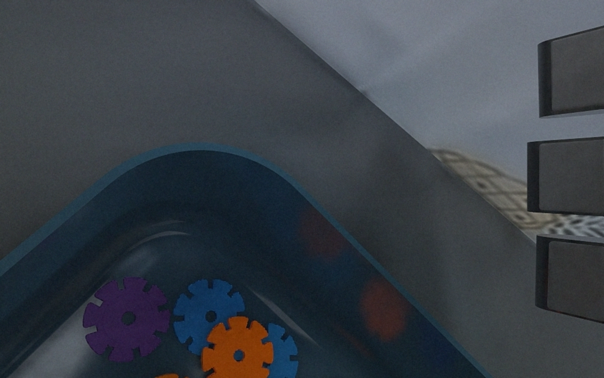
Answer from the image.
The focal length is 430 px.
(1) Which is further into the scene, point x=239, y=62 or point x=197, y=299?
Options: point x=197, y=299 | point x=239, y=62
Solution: point x=239, y=62
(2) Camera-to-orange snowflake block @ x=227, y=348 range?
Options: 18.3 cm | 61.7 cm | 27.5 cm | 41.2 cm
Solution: 18.3 cm
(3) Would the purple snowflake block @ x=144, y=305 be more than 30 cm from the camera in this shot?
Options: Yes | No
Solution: No
